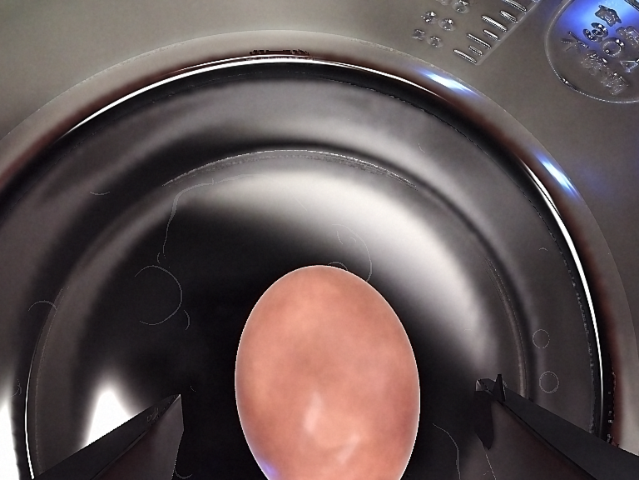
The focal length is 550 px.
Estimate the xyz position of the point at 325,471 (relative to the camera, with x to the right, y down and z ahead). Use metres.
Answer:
(0.001, 0.046, 0.109)

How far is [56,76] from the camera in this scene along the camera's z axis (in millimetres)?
131

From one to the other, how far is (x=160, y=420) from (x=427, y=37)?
110 mm

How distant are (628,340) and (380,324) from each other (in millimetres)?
87

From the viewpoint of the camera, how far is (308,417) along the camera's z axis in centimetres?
10.8

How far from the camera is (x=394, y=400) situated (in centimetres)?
11.2

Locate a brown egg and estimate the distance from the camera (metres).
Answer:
[314, 402], 0.108 metres

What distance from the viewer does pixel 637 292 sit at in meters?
0.147

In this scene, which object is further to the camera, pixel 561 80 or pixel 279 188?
pixel 279 188

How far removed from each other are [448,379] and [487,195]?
5.5cm

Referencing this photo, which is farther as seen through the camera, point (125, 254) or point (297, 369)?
point (125, 254)

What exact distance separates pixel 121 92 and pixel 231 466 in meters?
0.102

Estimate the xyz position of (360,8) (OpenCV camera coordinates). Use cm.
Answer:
(1.0, -5.7, 13.5)

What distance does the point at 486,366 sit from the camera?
0.154 m

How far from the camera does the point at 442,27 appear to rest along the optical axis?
0.435 feet

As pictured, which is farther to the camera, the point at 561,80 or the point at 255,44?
the point at 255,44

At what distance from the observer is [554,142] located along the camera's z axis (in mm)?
148

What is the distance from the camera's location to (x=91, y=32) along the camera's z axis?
124 millimetres
